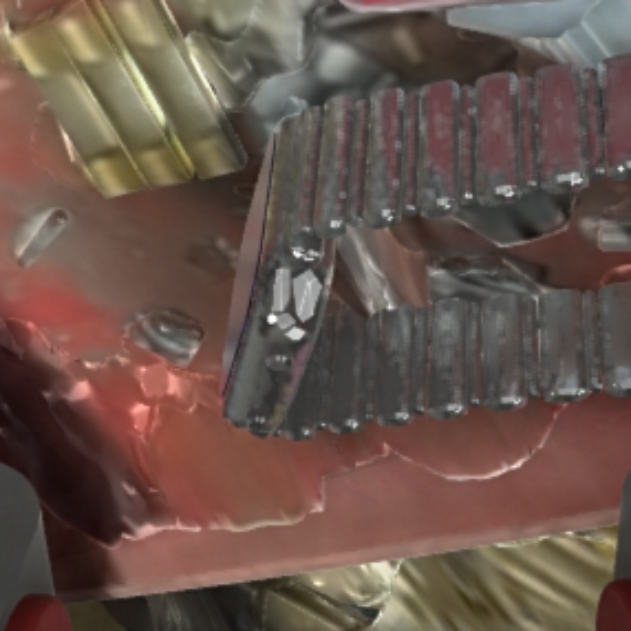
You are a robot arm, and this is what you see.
depth reading for point (x=351, y=279): 17.7 centimetres
est. distance point (x=351, y=279) to point (x=230, y=546): 5.6 centimetres
deeper of the silver watch band seen at (x=272, y=316) and point (x=488, y=495): point (x=488, y=495)
farther one between point (x=552, y=583) and point (x=144, y=148): point (x=552, y=583)
sensor-to-point (x=151, y=268) distance: 20.2 centimetres
